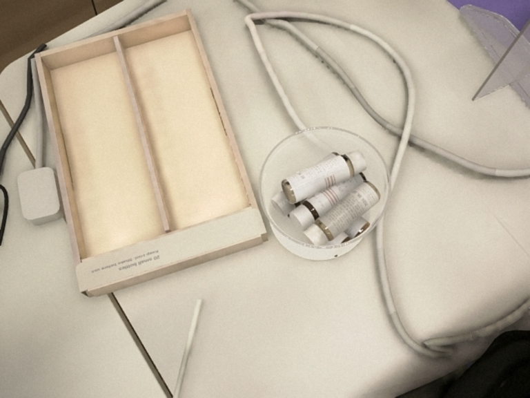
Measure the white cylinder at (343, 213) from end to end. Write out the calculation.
Physical span: about 6.3 cm
Opposite edges: (322, 231), (375, 187)
Span in the image = sqrt((375 - 322)^2 + (231 - 187)^2) = 69 px
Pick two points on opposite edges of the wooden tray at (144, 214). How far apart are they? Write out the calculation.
Physical span: about 18.0 cm
Opposite edges: (58, 177), (230, 124)
Span in the image = sqrt((230 - 58)^2 + (177 - 124)^2) = 180 px
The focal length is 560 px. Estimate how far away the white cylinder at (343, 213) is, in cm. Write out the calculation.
Distance from the camera = focal length * physical span / span in the image = 560 * 6.3 / 69 = 51.1 cm
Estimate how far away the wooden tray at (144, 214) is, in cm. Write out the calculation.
Distance from the camera = focal length * physical span / span in the image = 560 * 18.0 / 180 = 56.0 cm
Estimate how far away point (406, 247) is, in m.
0.543
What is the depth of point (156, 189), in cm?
55.0
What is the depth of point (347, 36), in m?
0.637
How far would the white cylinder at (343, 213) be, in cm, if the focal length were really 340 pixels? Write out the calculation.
Distance from the camera = focal length * physical span / span in the image = 340 * 6.3 / 69 = 31.0 cm
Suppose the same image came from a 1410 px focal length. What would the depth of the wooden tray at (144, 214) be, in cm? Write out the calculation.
Distance from the camera = focal length * physical span / span in the image = 1410 * 18.0 / 180 = 141.0 cm
